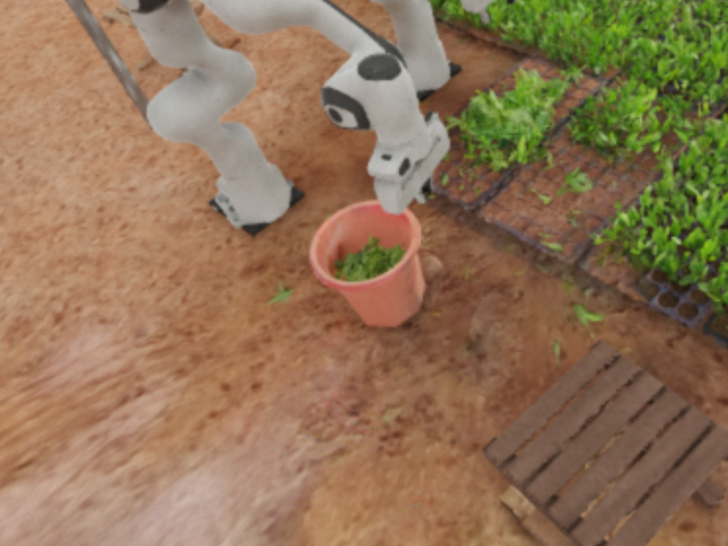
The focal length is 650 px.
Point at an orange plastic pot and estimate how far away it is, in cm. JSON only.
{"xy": [386, 306], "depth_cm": 128.2}
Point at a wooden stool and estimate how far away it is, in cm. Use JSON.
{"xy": [570, 535], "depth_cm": 83.6}
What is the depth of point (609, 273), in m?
1.306
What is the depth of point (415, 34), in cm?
171.3
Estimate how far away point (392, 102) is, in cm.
104.2
